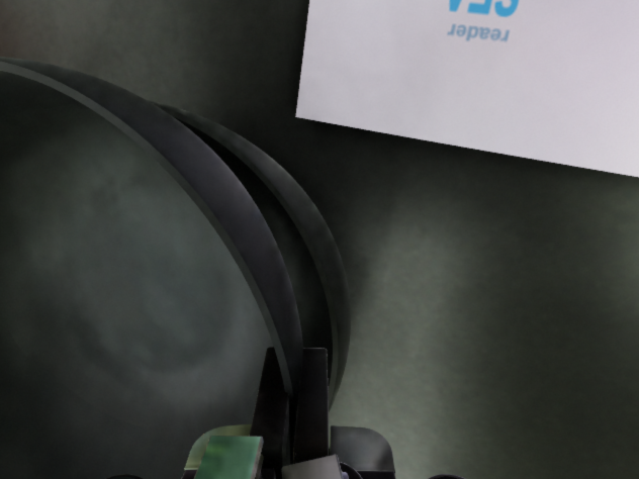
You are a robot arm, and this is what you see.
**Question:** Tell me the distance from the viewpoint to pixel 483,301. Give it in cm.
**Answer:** 20.2 centimetres

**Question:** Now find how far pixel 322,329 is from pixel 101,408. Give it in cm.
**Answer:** 10.2 centimetres

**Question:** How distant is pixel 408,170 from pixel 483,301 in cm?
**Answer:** 6.7 centimetres

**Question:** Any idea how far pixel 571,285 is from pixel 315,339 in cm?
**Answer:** 11.4 centimetres

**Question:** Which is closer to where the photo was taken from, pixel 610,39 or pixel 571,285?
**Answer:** Pixel 610,39

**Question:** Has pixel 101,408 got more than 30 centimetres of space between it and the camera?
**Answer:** No

